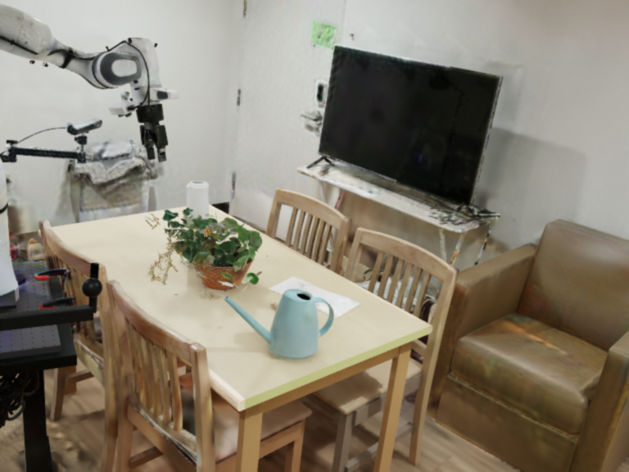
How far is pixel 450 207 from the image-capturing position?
11.131 ft

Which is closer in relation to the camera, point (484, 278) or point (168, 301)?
point (168, 301)

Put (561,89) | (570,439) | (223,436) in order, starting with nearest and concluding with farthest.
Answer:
1. (223,436)
2. (570,439)
3. (561,89)

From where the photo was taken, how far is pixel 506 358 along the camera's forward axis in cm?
260.8

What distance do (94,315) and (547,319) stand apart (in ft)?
6.420

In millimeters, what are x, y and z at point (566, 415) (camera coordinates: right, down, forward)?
(928, 659, 2434)

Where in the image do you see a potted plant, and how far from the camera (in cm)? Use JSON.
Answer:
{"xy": [219, 263], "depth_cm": 210.5}

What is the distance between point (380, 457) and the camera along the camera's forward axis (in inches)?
88.13

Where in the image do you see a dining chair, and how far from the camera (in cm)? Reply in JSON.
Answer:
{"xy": [203, 447], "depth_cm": 175.7}

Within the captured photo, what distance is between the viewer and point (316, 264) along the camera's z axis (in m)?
2.466

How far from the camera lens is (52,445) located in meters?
2.472

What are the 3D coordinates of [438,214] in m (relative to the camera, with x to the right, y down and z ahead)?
(0.617, -0.108, 3.285)

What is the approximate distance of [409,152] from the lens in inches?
134.12

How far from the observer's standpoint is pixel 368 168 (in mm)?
3622

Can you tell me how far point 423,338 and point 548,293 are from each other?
717 millimetres

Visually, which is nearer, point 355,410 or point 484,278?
point 355,410

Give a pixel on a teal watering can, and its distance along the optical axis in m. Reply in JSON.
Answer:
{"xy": [301, 321], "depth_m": 1.791}

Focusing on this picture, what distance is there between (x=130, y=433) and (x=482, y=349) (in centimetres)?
138.9

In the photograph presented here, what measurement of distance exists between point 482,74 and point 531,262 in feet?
2.956

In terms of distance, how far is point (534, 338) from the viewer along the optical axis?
9.153 ft
